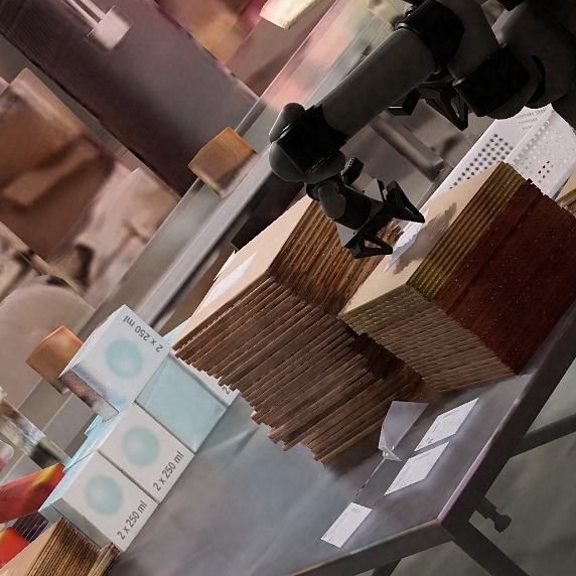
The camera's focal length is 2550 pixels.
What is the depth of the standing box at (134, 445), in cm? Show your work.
Physical size ≈ 17.8 cm
Opposite edges: (108, 427), (178, 477)
Size in the image = √((178 − 108)² + (477 − 427)²) = 86 px
Distance = focal length × physical size / size in the image = 2550 × 17.8 / 86 = 527.8 cm
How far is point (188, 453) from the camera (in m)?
5.311
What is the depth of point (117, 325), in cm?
532.5
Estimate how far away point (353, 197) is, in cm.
389.0
